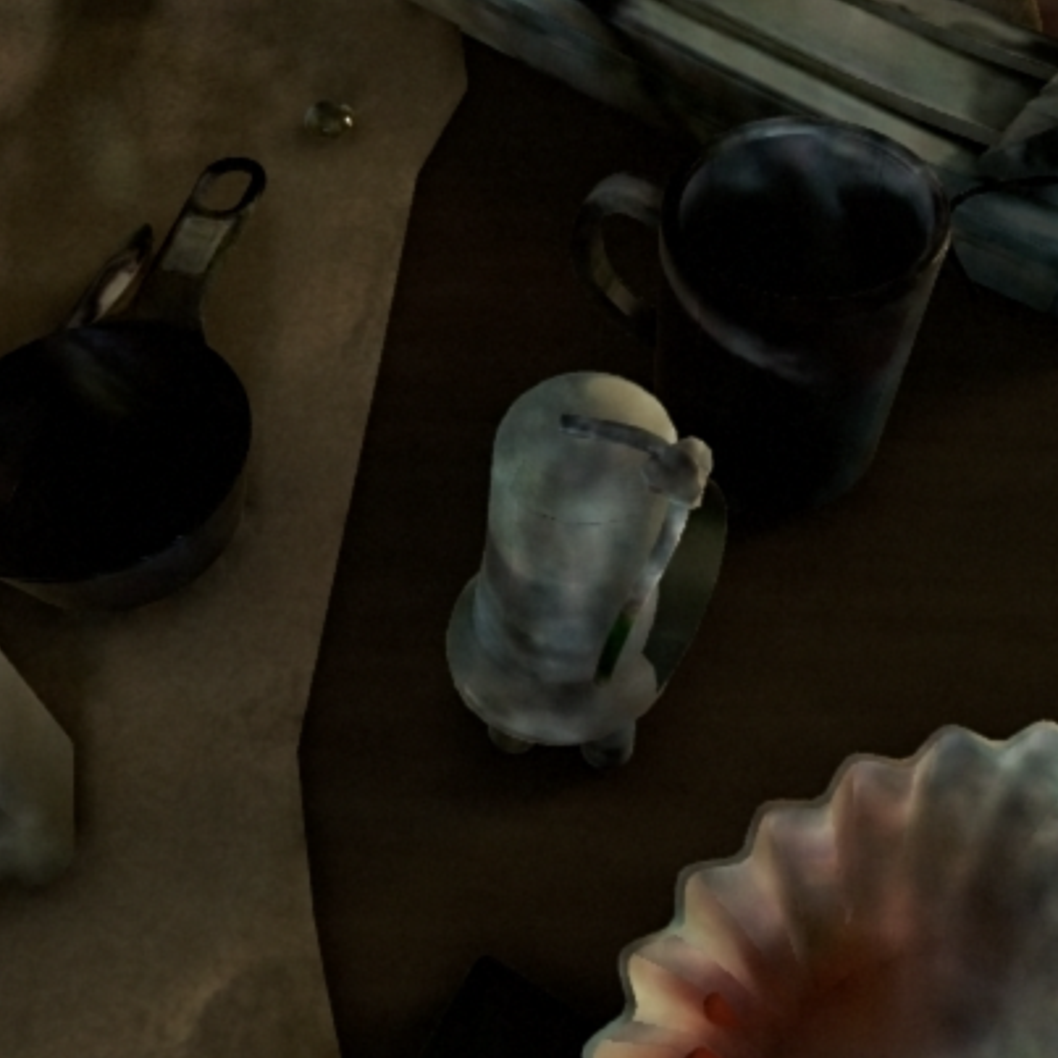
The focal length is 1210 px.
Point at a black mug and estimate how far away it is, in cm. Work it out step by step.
Location: (765, 208)
Opposite edges: (653, 381), (946, 194)
Apparent size = sqrt((946 - 653)^2 + (381 - 194)^2) = 348 px
Real size: about 8.8 cm
Depth = focal length * real size / apparent size = 1210 * 8.8 / 348 = 30.6 cm
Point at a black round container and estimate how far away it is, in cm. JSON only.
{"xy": [108, 494], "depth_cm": 36.8}
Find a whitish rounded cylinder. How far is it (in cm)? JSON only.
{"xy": [560, 507], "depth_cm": 22.9}
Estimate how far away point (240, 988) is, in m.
0.291
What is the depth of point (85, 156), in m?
0.453
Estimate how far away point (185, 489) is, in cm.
36.7
